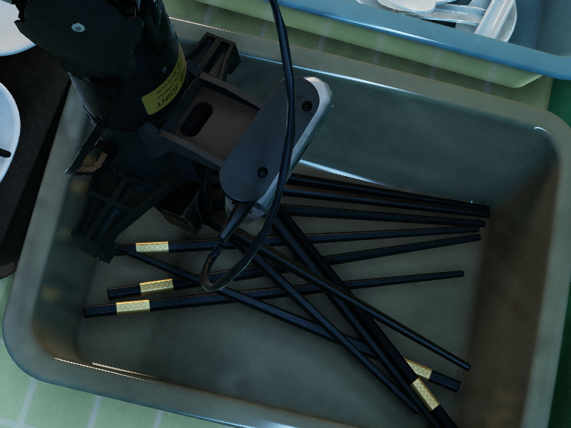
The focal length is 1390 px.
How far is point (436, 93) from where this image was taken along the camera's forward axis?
2.717 ft

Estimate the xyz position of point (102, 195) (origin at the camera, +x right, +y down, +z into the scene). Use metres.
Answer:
(-0.099, -0.010, 0.752)

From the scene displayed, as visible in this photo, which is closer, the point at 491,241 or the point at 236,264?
the point at 236,264

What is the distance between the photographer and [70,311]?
817 millimetres

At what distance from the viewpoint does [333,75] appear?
0.824 metres

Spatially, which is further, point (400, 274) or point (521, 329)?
point (400, 274)

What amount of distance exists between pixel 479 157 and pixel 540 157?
0.133ft

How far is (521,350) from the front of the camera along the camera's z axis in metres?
0.799

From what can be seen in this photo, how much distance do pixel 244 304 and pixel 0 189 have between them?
6.66 inches

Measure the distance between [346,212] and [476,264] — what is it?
0.090 meters

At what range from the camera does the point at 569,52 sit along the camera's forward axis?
883 millimetres

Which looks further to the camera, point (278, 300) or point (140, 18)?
point (278, 300)

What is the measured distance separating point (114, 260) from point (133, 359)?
64 millimetres

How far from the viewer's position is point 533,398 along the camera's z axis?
30.44 inches

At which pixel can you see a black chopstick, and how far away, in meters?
[354, 302], 0.818 meters

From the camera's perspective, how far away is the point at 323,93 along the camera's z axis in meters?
0.727

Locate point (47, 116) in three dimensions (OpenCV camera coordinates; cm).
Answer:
(-15.2, -6.2, 88.5)

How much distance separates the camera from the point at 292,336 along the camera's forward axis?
85.8 centimetres
